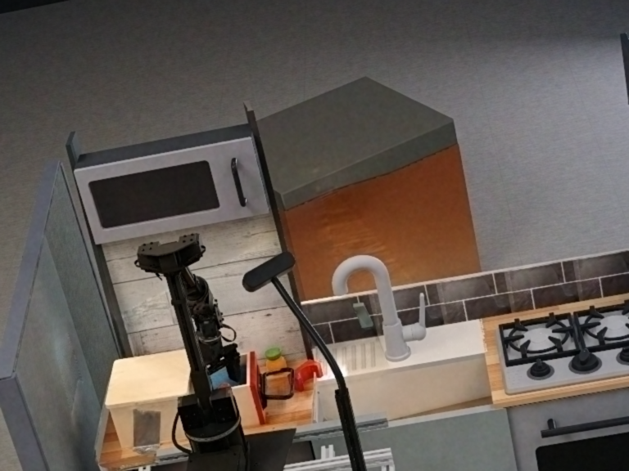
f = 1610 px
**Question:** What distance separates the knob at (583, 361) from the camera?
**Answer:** approx. 2.79 m

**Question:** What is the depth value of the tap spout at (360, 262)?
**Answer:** approx. 2.88 m

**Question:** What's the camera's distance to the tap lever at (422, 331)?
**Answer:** approx. 2.95 m

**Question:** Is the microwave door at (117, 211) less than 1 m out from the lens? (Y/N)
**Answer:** N

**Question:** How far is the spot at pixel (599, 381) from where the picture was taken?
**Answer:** approx. 2.79 m

